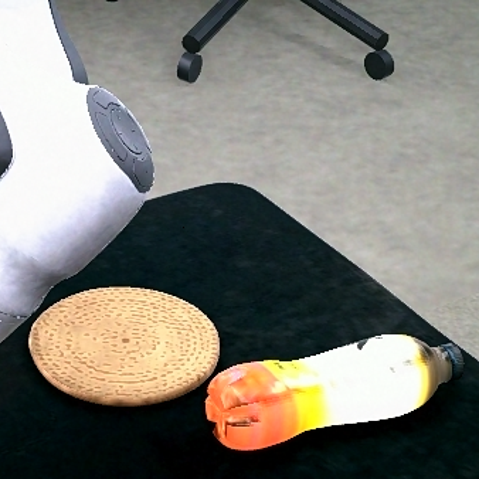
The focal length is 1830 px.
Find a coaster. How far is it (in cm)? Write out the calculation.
Position in the image: (105, 357)
Edge pixels: (29, 347), (219, 347)
Apparent size = 219 - 29 = 190 px
Physical size ≈ 15.5 cm
Depth = focal length · physical size / apparent size = 1830 · 15.5 / 190 = 149.3 cm
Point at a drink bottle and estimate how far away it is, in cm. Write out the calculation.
Position in the image: (369, 386)
Edge pixels: (206, 415), (451, 364)
Apparent size = √((451 - 206)² + (415 - 364)²) = 250 px
Physical size ≈ 20.3 cm
Depth = focal length · physical size / apparent size = 1830 · 20.3 / 250 = 148.6 cm
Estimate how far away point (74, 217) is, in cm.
109.8
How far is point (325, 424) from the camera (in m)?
1.417
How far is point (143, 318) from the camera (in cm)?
153.4
